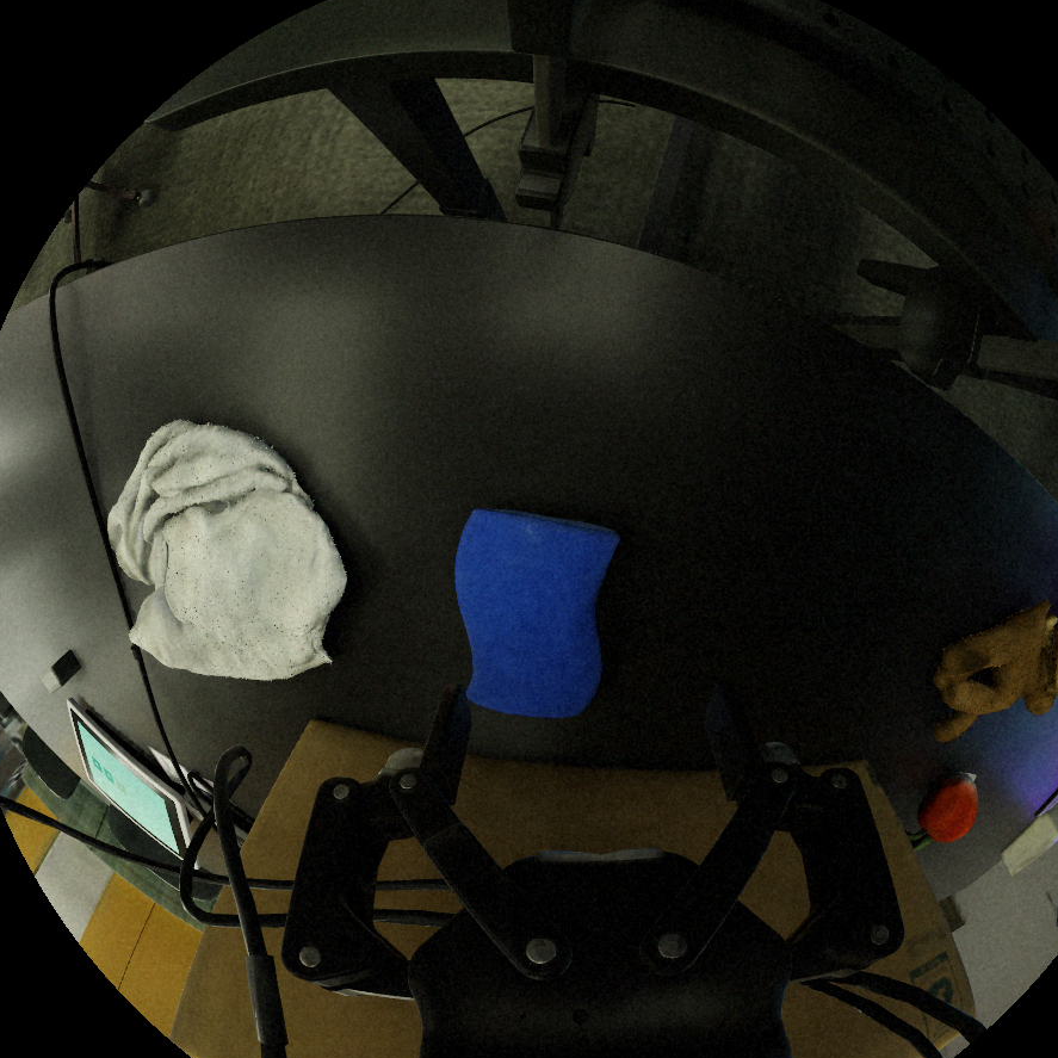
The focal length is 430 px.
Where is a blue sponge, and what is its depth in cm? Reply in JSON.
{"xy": [551, 569], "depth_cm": 18.3}
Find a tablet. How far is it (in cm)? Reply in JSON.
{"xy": [166, 815], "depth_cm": 33.7}
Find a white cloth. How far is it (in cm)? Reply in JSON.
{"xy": [216, 596], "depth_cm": 17.2}
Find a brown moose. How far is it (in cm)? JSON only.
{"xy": [1001, 648], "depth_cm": 20.1}
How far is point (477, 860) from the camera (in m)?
0.077
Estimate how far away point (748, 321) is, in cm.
15.4
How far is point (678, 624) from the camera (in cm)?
22.3
